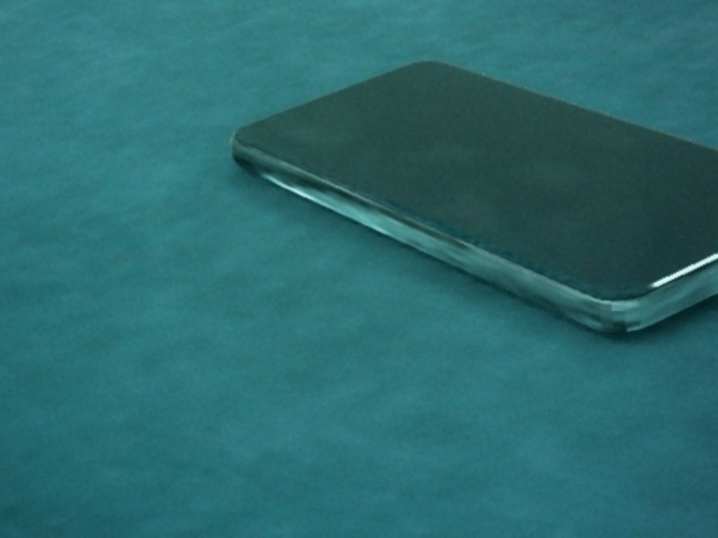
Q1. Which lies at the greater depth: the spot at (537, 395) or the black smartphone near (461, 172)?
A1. black smartphone near (461, 172)

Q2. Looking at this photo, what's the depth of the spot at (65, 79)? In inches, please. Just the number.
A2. 27.4

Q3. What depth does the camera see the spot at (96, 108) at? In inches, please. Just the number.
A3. 26.3

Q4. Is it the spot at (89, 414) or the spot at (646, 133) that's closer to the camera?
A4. spot at (89, 414)

